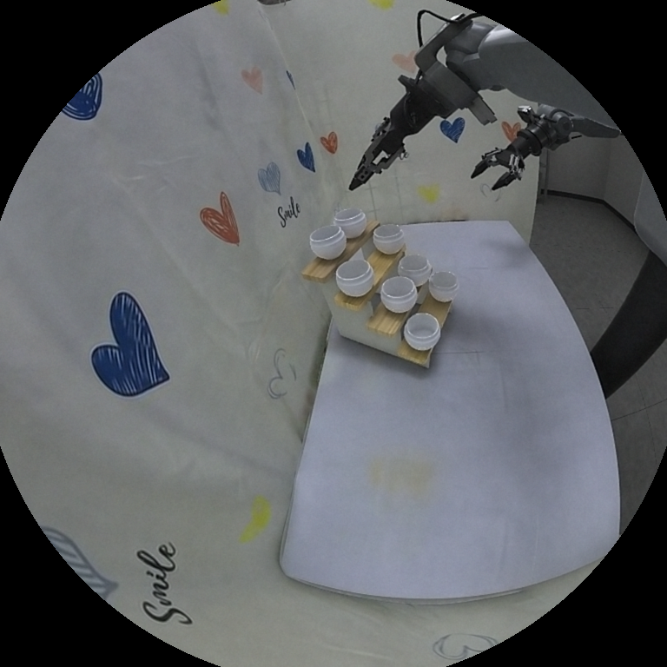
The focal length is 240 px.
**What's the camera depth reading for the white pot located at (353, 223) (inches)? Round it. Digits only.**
15

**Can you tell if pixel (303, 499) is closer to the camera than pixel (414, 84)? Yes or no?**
No.

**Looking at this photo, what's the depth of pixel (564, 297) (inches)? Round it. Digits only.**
45

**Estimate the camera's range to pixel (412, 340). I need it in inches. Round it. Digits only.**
14

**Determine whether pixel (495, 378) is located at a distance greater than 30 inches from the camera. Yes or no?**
No.

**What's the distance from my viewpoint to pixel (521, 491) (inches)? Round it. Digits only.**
9

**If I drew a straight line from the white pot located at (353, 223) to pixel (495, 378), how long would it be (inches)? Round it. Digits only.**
15

